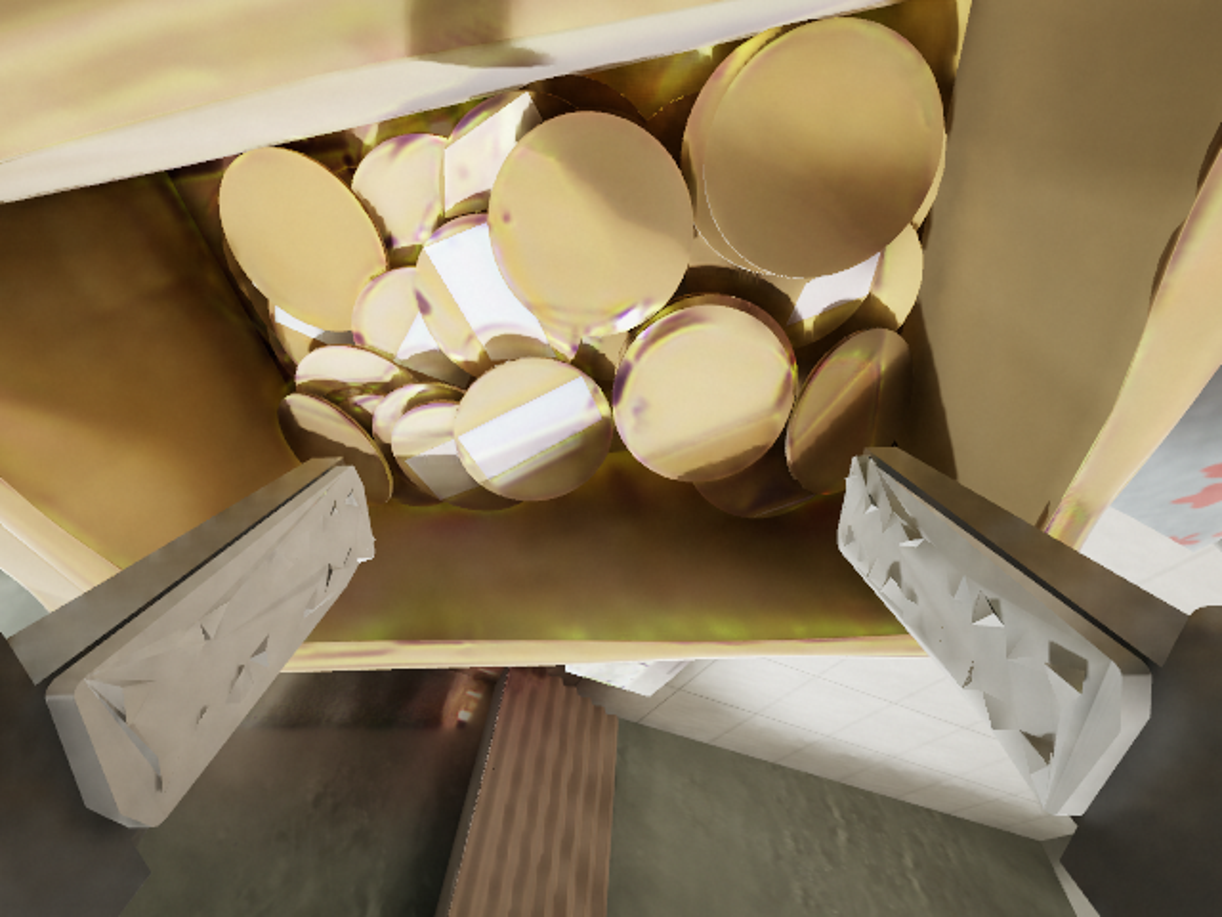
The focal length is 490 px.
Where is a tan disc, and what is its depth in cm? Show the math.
Pixel: (720, 373)
Edges: (613, 393), (792, 393)
Size in pixels = 792 - 613 = 179 px
True size ~ 5.6 cm
Distance = focal length * true size / size in pixels = 490 * 5.6 / 179 = 15.3 cm
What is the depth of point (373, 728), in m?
1.55
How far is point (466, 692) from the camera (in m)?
1.75
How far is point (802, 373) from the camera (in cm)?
16.0
